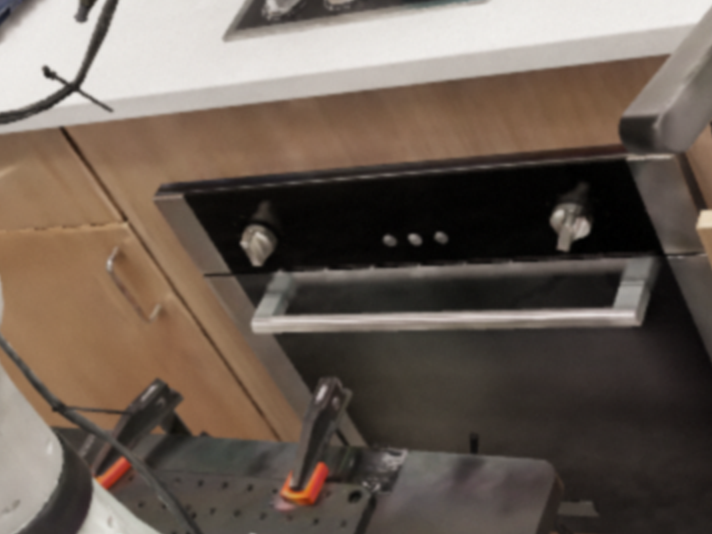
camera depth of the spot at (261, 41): 1.50 meters
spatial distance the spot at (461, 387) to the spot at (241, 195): 0.33 meters
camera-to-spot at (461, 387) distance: 1.70 meters
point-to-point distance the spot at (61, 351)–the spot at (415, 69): 0.83 meters
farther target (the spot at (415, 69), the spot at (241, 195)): The spot at (241, 195)
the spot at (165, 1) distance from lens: 1.66 meters
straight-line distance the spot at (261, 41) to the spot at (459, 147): 0.23 meters
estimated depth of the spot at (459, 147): 1.45 meters
